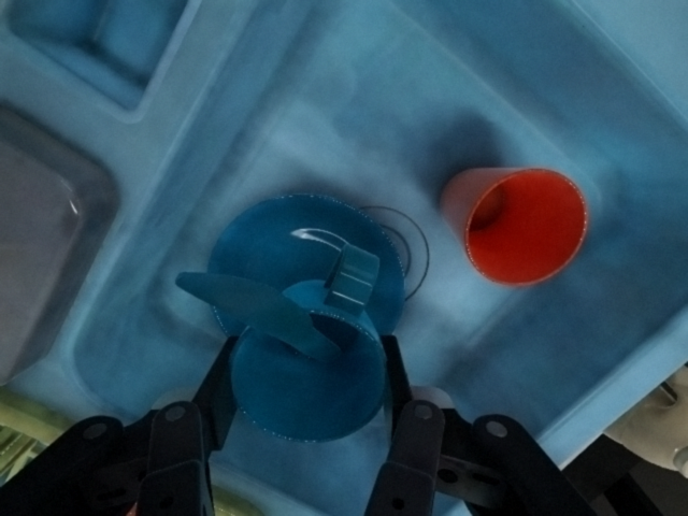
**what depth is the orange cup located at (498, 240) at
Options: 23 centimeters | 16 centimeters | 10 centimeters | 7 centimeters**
16 centimeters

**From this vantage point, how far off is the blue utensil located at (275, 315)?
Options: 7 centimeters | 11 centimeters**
11 centimeters

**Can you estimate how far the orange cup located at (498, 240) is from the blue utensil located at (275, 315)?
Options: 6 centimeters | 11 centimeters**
11 centimeters

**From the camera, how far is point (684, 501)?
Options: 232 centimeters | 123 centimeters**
123 centimeters

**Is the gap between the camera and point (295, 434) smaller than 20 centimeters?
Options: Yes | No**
Yes

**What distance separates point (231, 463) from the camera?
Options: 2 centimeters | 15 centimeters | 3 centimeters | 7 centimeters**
15 centimeters

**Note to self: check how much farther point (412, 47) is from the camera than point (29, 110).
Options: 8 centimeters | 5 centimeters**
5 centimeters

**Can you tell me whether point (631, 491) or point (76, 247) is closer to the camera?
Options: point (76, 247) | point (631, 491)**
point (76, 247)

